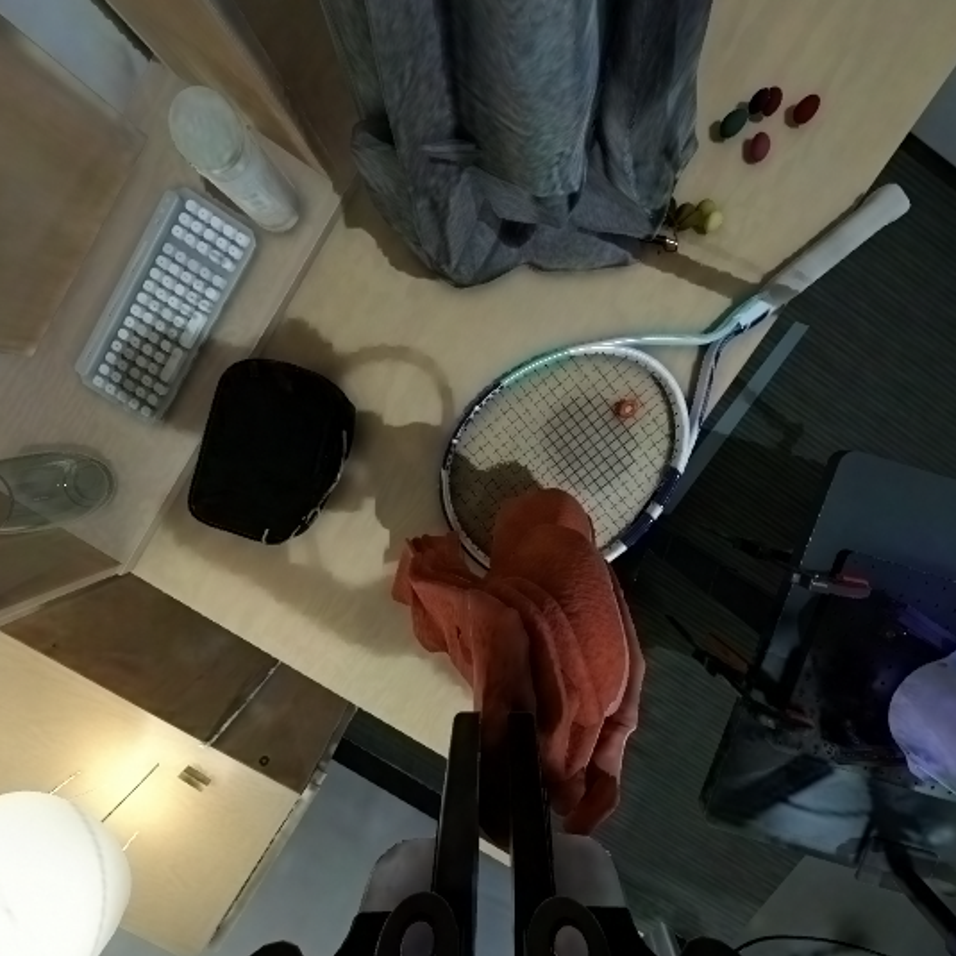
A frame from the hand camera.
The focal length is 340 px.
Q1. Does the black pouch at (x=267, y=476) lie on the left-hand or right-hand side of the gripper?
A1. The answer is left.

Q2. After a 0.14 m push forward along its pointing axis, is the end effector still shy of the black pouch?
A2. Yes.

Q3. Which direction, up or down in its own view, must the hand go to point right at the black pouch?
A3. Move up in the image.

